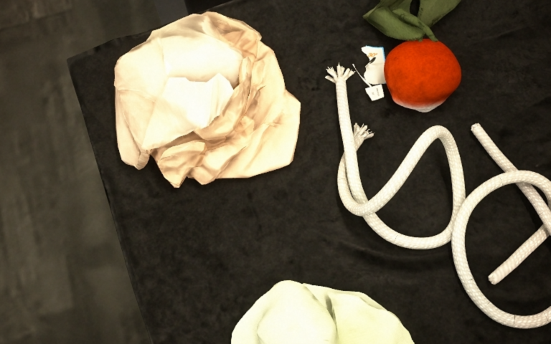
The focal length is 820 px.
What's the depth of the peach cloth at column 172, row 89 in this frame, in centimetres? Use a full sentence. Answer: Looking through the camera, the peach cloth at column 172, row 89 is about 86.7 centimetres away.
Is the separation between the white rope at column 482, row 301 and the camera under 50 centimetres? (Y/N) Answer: N
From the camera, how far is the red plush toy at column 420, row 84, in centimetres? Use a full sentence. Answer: The red plush toy at column 420, row 84 lies at roughly 88.8 centimetres from the camera.
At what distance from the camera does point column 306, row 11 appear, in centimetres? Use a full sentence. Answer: The distance between the camera and point column 306, row 11 comes out to 99.6 centimetres.
